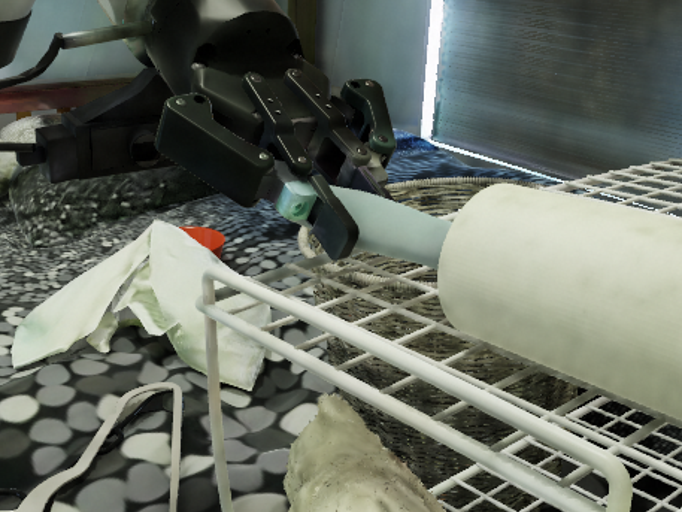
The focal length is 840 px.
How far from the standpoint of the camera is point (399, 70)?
7.367ft

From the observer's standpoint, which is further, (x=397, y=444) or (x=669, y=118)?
(x=669, y=118)

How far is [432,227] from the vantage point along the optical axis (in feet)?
1.164

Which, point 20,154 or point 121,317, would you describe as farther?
point 121,317

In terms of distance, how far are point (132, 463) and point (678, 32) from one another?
132.1 centimetres

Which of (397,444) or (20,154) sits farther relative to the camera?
(397,444)

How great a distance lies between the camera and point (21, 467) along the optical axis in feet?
2.664

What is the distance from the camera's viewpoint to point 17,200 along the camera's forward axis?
60.72 inches

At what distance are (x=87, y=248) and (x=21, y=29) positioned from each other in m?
0.940

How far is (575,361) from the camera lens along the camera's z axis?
0.918ft

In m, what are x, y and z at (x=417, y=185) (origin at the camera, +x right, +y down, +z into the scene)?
(0.080, -0.074, 0.881)

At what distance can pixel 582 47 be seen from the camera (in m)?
1.774

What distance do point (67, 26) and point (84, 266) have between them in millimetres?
1032

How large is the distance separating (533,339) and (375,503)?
152 mm

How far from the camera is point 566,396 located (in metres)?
0.730

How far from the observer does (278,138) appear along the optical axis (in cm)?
39.7

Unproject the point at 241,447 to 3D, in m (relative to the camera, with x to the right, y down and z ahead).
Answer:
(-0.106, 0.203, 0.882)

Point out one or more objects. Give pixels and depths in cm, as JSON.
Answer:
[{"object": "white cloth", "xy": [135, 294], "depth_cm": 106.7}, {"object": "lint roller", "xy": [629, 333], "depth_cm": 25.7}, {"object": "black hanger", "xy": [0, 490], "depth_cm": 76.0}, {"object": "white hanger", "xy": [42, 496], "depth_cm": 75.1}]
